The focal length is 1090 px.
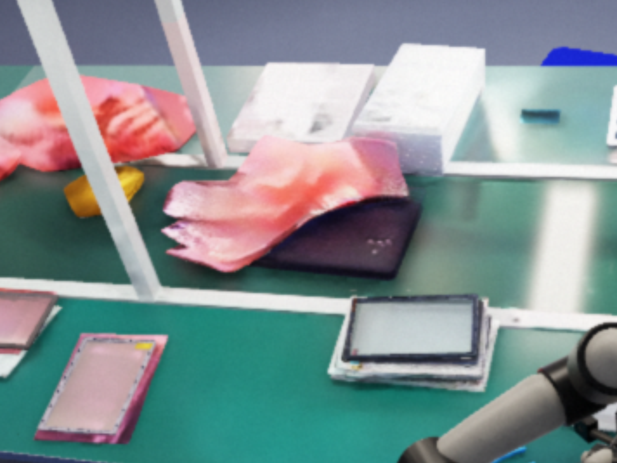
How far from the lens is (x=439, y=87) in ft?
8.341

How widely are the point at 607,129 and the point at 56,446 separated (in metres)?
1.400

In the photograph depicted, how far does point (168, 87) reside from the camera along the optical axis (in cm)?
298.0

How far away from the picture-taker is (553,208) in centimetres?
232.3

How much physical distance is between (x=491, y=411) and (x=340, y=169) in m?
1.083

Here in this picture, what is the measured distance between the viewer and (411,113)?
8.133 ft

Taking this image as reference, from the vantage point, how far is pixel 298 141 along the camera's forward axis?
2608 millimetres

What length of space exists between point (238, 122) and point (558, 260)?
0.914 meters

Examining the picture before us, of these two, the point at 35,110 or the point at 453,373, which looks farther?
the point at 35,110

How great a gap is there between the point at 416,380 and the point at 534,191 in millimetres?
599

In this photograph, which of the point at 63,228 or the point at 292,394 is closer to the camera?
the point at 292,394

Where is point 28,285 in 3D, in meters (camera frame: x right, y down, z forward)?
(-0.613, 0.119, 2.418)

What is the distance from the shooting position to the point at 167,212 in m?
2.484

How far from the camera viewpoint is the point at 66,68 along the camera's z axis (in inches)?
77.14

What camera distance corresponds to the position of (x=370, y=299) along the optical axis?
2.112 meters

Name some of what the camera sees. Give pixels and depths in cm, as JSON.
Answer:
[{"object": "crumpled red bag", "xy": [288, 186], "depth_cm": 242.6}]

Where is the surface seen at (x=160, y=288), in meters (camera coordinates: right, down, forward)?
(-0.313, 0.121, 2.324)

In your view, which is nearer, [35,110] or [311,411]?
[311,411]
